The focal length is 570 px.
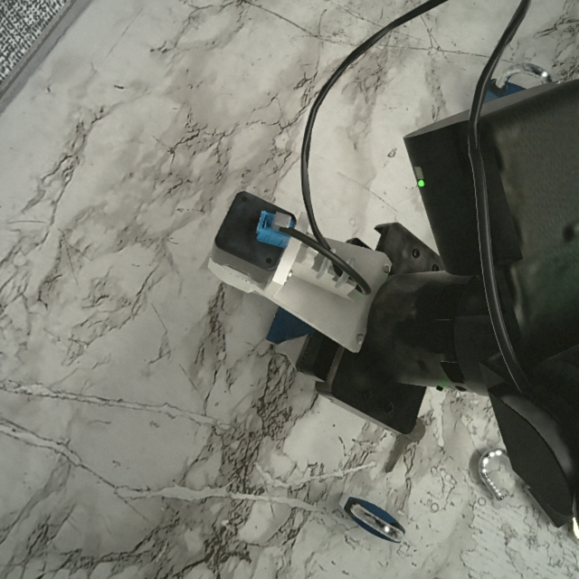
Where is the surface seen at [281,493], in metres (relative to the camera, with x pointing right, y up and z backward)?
(-0.005, -0.133, -0.372)

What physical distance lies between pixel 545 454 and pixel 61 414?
0.32 meters

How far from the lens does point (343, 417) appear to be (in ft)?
1.26

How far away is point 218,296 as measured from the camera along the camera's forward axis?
40.7cm

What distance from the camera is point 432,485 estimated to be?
14.64 inches

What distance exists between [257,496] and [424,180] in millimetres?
244

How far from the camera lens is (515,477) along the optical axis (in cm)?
37.3

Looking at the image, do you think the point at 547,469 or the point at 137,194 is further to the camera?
the point at 137,194

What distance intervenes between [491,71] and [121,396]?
0.31m

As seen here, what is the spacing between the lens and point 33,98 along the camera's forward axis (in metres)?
0.45

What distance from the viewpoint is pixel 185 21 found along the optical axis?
18.38 inches

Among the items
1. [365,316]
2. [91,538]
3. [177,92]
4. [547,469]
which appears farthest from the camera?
[177,92]

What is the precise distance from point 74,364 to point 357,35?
335mm

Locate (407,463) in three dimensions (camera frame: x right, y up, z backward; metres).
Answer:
(0.078, -0.115, -0.376)

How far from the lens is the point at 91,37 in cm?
46.4

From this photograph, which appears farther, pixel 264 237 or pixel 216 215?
pixel 216 215

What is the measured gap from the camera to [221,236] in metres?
0.26
